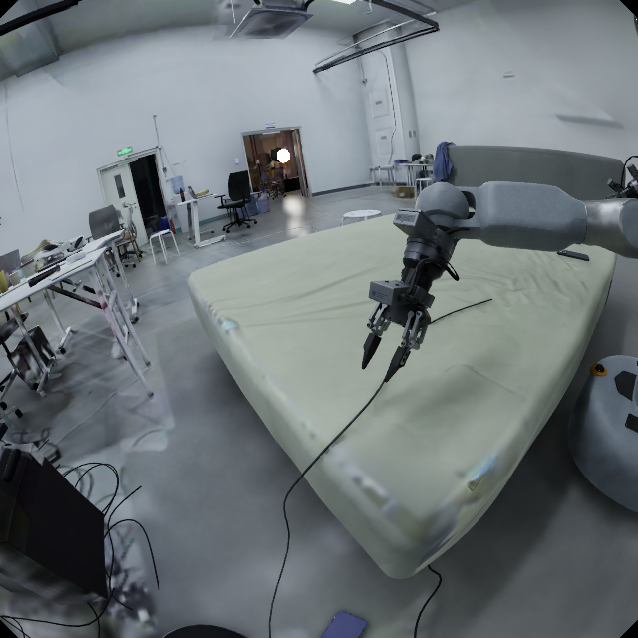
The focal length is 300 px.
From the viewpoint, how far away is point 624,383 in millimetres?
595

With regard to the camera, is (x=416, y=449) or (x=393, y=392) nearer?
(x=416, y=449)

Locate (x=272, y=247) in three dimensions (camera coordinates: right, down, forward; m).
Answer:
(-0.252, -0.387, 1.598)

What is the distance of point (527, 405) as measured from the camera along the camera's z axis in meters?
0.434

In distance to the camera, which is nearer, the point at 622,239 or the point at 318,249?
the point at 622,239

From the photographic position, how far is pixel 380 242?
1.397 m

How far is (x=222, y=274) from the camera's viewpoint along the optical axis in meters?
1.318

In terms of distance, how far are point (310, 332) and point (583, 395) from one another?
892 millimetres

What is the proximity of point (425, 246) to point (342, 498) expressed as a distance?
418 millimetres

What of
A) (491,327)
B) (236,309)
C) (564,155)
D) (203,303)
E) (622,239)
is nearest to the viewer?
(622,239)

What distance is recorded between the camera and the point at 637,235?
0.248 metres

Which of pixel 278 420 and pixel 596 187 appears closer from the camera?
pixel 278 420

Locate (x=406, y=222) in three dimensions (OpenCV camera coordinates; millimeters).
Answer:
(124, -137, 403)

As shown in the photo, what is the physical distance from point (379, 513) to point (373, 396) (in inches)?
8.37

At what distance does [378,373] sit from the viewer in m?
0.590

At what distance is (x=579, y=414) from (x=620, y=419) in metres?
0.154

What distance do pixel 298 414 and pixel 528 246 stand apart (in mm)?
491

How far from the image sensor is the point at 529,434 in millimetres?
404

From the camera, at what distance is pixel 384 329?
0.499 m

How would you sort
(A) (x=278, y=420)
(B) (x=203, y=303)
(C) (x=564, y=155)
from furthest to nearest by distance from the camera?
(C) (x=564, y=155) → (B) (x=203, y=303) → (A) (x=278, y=420)

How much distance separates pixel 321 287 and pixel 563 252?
3.589 feet

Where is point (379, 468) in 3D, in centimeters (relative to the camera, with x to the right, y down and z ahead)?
(8.8, 21.8, 39.9)

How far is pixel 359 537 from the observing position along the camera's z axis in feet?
1.478
